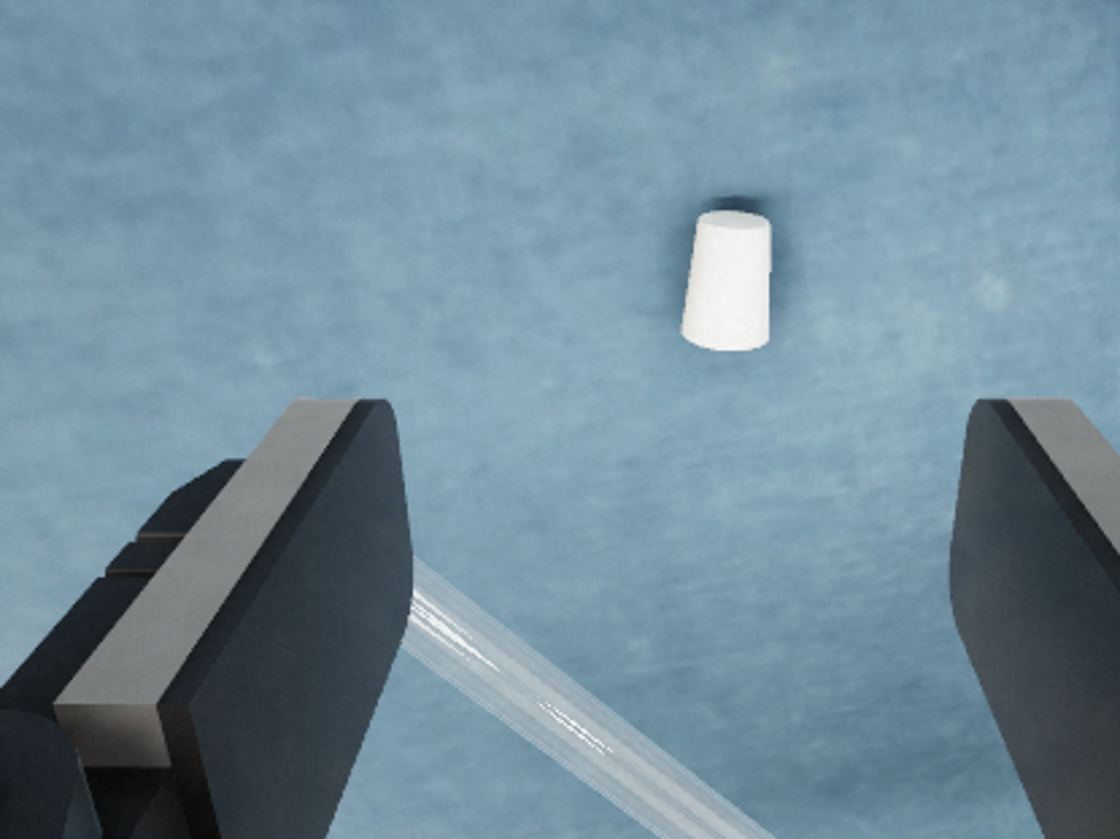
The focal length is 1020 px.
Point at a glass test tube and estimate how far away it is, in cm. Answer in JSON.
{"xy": [460, 654], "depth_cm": 26.4}
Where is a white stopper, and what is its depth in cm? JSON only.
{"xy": [713, 287], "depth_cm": 22.1}
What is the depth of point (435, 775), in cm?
31.0
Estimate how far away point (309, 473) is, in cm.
7.0
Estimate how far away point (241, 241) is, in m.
0.232
